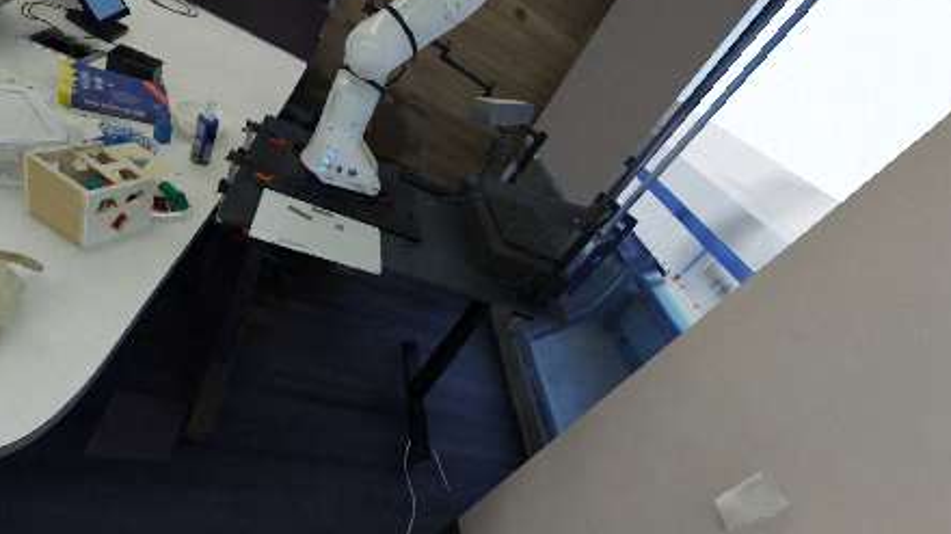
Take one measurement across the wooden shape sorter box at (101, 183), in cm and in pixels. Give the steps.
True span ≈ 21.3 cm
Edge pixels: (95, 140), (109, 242)
Apparent span = √((109 − 95)² + (242 − 140)²) = 103 px
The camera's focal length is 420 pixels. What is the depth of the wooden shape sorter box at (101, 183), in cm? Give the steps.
Distance from the camera = focal length × true span / apparent span = 420 × 21.3 / 103 = 86.9 cm
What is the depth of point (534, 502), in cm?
121.5
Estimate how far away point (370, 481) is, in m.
1.588
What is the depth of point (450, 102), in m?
2.852
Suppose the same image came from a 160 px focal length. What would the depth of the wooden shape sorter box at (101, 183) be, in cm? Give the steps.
Distance from the camera = focal length × true span / apparent span = 160 × 21.3 / 103 = 33.1 cm
